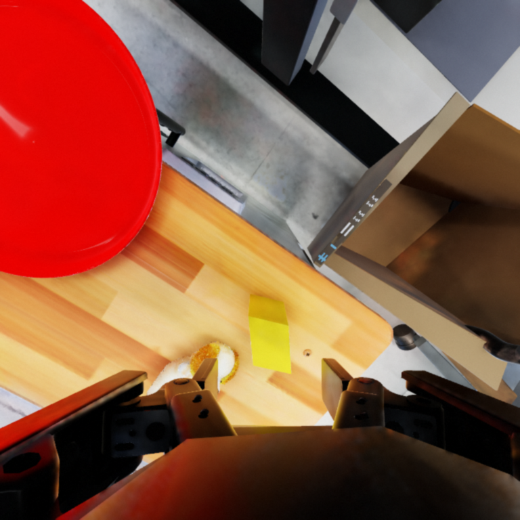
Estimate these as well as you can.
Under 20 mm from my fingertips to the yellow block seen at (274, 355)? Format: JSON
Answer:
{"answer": false}
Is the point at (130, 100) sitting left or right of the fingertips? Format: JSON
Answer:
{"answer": "left"}
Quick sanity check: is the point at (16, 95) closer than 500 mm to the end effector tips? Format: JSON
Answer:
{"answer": true}
